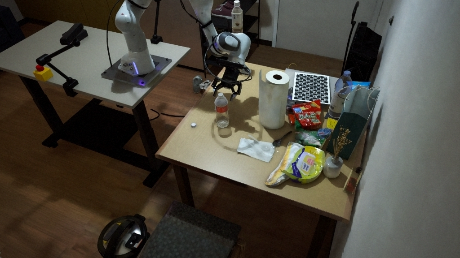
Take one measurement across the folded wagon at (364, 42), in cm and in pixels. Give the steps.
Physical span ≈ 22.0 cm
Opposite edges: (348, 39), (379, 45)
Apparent span = √((379 − 348)² + (45 − 39)²) = 32 px
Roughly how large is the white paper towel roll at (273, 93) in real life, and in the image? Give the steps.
Physical span ≈ 29.9 cm
Opposite edges: (272, 128), (274, 70)
Apparent span = √((274 − 272)² + (128 − 70)²) = 58 px
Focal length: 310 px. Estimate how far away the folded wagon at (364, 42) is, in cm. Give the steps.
Depth = focal length × physical span ÷ apparent span = 310 × 22.0 ÷ 32 = 213.1 cm
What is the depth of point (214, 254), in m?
1.435
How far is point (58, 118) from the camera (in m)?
2.538
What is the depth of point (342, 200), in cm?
128.7
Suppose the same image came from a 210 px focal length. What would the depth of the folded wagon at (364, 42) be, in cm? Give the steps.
Depth = focal length × physical span ÷ apparent span = 210 × 22.0 ÷ 32 = 144.4 cm
